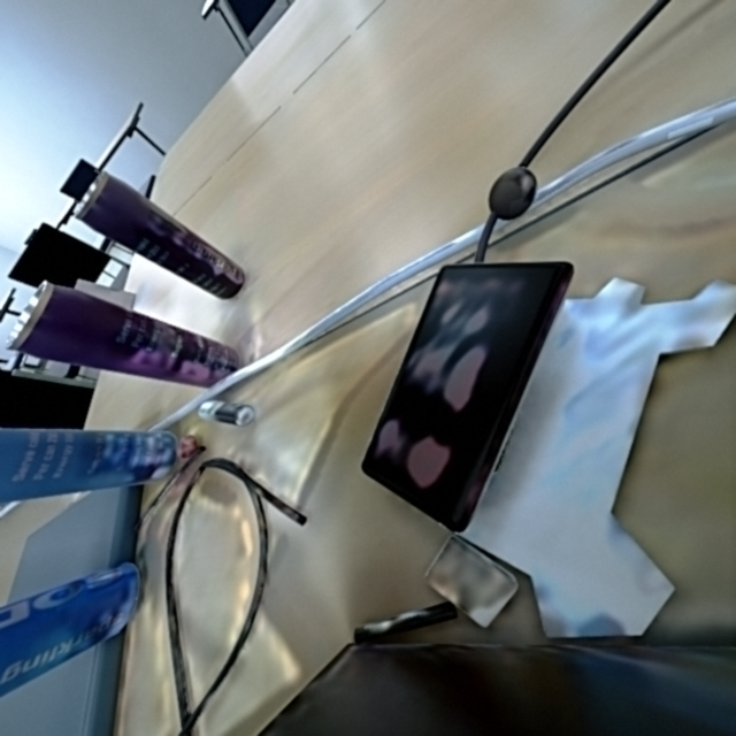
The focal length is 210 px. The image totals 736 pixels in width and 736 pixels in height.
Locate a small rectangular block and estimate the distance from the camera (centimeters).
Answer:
(478, 596), 9.8 centimeters

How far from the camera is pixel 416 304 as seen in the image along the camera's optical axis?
163 millimetres

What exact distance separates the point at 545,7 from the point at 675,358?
13.56 inches

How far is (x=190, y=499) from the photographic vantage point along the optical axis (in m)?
0.211

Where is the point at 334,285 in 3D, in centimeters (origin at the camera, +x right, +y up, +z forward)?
(-3.4, 8.3, 21.6)

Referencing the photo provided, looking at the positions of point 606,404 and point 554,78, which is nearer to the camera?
point 606,404

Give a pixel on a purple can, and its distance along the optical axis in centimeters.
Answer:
(146,346), 17.2 centimeters

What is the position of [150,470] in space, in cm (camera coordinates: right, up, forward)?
(-21.8, -10.3, 21.5)

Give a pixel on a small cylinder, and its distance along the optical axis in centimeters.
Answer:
[245, 415], 19.4 centimeters

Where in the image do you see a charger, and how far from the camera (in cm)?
(455, 376), 10.4 cm

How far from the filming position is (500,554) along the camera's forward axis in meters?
0.100

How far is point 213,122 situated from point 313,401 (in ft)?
3.107

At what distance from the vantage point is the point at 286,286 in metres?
0.249

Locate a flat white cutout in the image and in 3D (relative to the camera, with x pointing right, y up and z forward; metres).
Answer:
[611, 352], at (0.117, 0.007, 0.103)

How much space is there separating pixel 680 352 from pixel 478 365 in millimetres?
91

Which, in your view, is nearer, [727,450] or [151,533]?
[727,450]

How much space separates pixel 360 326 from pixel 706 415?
0.182m

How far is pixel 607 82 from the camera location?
15.3 cm

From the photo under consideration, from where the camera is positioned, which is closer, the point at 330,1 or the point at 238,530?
the point at 238,530

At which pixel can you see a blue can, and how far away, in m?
[46,623], 0.158 m

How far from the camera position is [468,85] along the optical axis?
0.213 m

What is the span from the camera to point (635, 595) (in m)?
0.081

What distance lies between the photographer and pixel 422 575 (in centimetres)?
11.6
